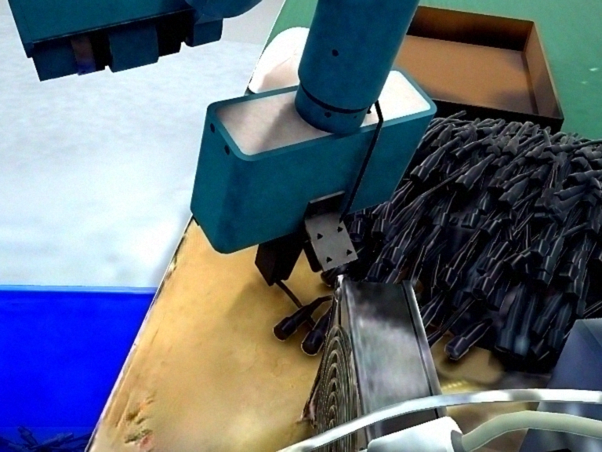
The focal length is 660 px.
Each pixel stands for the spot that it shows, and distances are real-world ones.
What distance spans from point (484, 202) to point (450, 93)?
36.1 cm

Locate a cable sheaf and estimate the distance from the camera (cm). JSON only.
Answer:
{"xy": [483, 322], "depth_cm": 46.9}

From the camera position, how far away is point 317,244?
417 mm

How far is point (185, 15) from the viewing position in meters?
0.52

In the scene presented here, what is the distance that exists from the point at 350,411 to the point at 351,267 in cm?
24.1

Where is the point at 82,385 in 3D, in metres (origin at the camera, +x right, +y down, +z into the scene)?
(-0.413, 0.302, 1.250)

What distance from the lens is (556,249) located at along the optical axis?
47.9 centimetres

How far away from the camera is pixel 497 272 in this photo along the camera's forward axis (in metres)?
0.47

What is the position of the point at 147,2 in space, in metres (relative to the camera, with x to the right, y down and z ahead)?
(-0.110, -0.160, 0.474)

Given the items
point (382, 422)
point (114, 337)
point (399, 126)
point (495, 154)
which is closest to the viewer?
point (382, 422)

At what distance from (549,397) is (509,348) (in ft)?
0.84

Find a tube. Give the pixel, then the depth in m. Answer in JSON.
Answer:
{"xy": [461, 397], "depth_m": 0.215}

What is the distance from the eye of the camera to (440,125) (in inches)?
23.95

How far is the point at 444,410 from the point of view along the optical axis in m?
0.28

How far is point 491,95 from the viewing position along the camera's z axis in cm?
84.8

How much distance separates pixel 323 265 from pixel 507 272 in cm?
14.7

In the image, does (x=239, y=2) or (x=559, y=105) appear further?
(x=559, y=105)

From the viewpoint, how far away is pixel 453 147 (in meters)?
0.59

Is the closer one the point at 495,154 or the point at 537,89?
the point at 495,154
